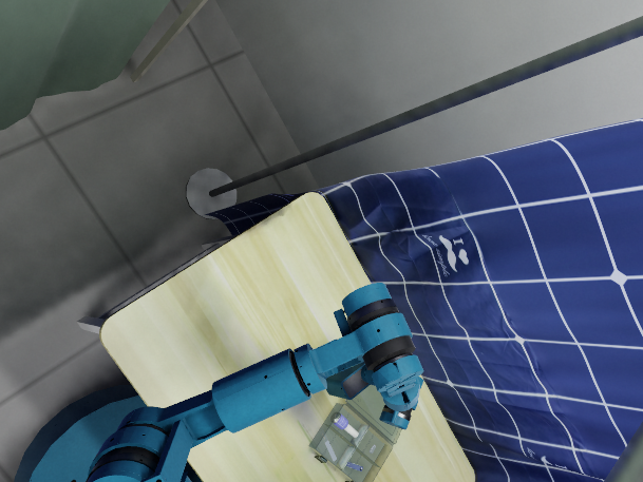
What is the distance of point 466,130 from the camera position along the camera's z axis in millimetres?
1603

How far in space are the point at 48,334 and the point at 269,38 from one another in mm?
1174

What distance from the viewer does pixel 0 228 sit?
6.035ft

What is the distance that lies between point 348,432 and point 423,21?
1.061 metres

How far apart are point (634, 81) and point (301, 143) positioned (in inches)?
52.25

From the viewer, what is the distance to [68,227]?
1.923 metres

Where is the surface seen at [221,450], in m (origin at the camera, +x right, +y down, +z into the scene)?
(-0.215, 0.462, 1.335)

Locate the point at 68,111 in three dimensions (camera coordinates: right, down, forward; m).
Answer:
(-0.763, -0.396, 1.949)

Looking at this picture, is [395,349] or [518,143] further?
[518,143]

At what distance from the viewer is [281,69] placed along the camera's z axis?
2125mm

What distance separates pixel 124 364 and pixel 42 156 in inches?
36.49

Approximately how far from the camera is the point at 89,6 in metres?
1.253

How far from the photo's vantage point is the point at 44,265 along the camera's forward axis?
188.5 cm

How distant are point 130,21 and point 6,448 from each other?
1236mm

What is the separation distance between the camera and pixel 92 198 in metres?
1.962

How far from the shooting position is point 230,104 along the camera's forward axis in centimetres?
220.8

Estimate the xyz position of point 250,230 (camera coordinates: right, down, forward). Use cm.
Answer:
(-15.7, -2.4, 140.7)

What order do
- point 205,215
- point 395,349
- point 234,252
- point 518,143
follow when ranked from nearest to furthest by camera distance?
point 395,349 → point 234,252 → point 518,143 → point 205,215

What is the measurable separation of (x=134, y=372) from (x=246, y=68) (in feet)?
4.399

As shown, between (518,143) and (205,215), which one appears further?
(205,215)

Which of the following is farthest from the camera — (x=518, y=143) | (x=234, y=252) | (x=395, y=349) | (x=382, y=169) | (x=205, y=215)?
(x=205, y=215)

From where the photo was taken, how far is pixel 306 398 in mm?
873

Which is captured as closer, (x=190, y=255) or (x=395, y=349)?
(x=395, y=349)
